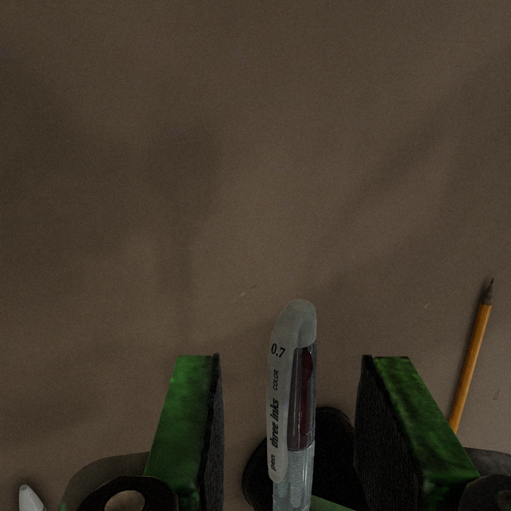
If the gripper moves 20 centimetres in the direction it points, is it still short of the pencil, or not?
Yes.
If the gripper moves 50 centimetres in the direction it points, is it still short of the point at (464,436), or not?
No.
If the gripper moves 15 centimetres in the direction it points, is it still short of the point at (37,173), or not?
No.
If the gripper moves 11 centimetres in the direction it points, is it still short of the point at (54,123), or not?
No.
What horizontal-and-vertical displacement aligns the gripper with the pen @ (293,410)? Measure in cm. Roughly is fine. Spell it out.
Right by zero centimetres; down by one centimetre.
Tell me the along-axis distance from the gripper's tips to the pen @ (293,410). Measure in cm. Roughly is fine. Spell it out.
One centimetre.
